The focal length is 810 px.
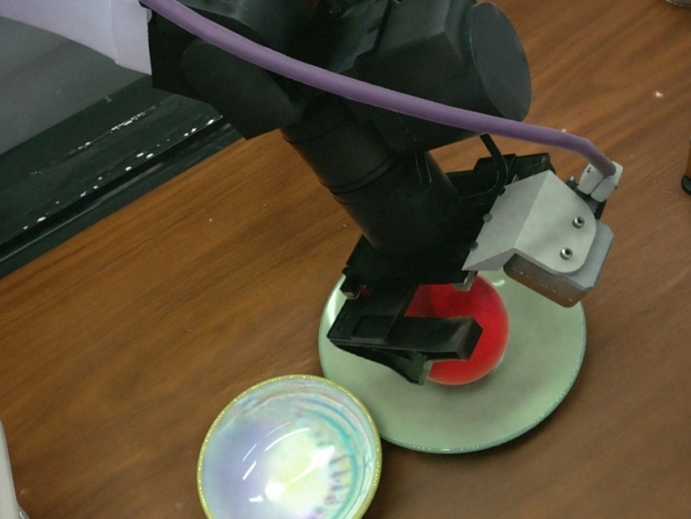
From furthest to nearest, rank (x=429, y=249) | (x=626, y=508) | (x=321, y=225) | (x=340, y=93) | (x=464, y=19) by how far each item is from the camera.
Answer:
(x=321, y=225) > (x=626, y=508) > (x=429, y=249) > (x=464, y=19) > (x=340, y=93)

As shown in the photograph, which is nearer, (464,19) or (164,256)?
(464,19)

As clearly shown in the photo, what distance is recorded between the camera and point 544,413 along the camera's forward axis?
515 millimetres

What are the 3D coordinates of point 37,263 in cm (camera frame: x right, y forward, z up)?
(-27.2, 71.2, -0.4)

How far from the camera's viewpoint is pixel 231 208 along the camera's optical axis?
70.7cm

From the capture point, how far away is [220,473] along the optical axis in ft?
1.748

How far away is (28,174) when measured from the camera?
30.70 inches

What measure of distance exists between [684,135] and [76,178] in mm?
541

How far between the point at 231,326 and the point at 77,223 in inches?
8.57

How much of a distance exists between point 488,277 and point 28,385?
1.209 feet

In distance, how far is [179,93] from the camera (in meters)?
0.385

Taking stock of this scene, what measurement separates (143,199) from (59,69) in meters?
0.235

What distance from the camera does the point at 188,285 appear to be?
0.665m

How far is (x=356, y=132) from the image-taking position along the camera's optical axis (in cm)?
39.7

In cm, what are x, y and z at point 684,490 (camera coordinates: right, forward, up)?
(20.7, 49.5, -14.1)

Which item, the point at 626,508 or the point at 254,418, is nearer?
the point at 626,508

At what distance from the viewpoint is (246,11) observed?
342mm

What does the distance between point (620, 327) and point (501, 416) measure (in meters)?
0.115

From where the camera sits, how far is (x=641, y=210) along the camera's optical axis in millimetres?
623

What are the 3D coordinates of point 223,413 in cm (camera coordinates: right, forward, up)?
(-8.2, 54.0, -10.3)

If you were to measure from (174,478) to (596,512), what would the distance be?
282 mm

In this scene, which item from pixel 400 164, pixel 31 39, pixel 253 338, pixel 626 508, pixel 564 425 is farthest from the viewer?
pixel 31 39

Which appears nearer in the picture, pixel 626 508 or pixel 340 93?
pixel 340 93
